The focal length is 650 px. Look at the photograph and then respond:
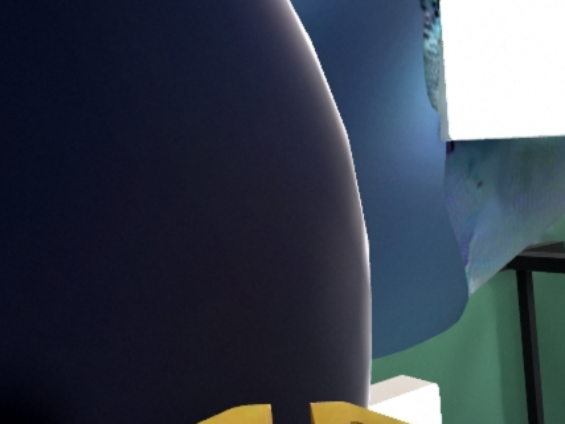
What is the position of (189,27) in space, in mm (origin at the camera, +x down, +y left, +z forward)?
(-39, 19, 134)

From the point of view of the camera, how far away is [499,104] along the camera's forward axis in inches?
24.88

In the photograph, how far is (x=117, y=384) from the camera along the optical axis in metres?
0.12

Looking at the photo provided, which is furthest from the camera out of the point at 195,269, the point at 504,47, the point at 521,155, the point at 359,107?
the point at 521,155

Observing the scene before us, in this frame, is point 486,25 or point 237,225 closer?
point 237,225

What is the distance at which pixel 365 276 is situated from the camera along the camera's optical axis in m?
0.19

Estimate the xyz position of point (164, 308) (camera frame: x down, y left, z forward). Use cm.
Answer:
(1.8, 2.2, 12.4)

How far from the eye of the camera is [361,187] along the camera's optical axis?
1.702 feet

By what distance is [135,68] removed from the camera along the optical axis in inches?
4.86

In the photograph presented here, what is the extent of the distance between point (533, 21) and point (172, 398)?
2.155ft

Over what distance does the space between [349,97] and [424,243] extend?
0.16 metres

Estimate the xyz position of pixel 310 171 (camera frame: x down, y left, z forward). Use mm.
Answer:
(-10, -7, 159)

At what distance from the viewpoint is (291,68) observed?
0.16 m

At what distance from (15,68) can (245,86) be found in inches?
2.04

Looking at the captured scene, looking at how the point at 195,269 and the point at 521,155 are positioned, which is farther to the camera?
the point at 521,155

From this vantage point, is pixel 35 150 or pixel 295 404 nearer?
pixel 35 150

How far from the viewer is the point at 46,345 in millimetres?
108

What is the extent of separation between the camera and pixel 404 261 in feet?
1.83

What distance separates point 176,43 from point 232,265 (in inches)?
1.88

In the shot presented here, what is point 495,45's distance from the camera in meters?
0.63

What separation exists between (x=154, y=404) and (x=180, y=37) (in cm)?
7.2

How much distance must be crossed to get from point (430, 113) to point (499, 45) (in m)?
0.12

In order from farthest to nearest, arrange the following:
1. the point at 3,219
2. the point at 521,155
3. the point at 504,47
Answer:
1. the point at 521,155
2. the point at 504,47
3. the point at 3,219
